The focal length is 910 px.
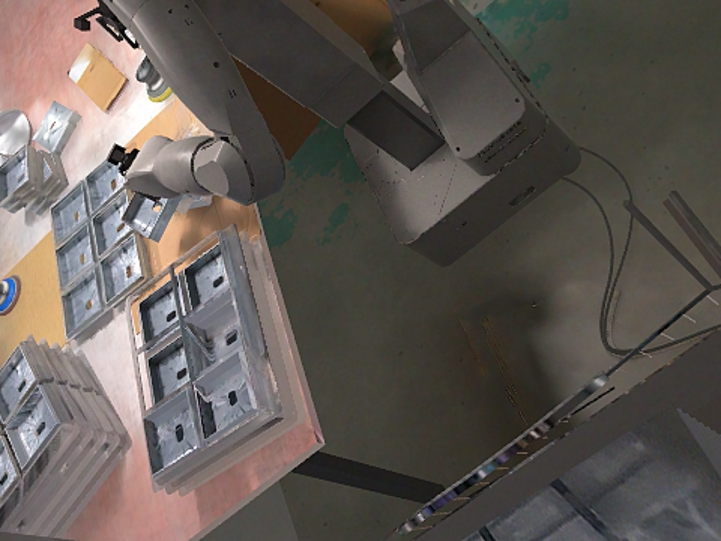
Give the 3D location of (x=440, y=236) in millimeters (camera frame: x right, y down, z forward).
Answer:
(210, -88, 2361)

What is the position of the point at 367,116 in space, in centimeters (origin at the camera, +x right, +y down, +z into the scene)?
(1.7, -37.5, 221.1)

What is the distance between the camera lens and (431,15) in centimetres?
206.5

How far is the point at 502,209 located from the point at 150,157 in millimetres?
1025

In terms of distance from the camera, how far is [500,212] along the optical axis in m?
2.372

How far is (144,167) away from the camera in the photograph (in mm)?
1671

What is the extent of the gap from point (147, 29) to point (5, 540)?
943 millimetres

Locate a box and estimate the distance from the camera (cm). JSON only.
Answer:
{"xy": [36, 412], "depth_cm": 201.2}

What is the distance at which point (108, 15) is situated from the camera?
221.4cm

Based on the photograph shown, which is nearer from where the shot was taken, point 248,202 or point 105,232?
point 248,202

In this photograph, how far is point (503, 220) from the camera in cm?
240.2

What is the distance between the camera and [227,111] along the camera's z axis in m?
1.401

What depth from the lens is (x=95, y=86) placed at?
258.7cm

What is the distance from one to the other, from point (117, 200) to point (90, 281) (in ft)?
0.709

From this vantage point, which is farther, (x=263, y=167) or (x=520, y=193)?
(x=520, y=193)

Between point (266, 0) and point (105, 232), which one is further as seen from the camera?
point (105, 232)

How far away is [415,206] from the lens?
236.9 centimetres

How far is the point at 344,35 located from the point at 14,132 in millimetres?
1183
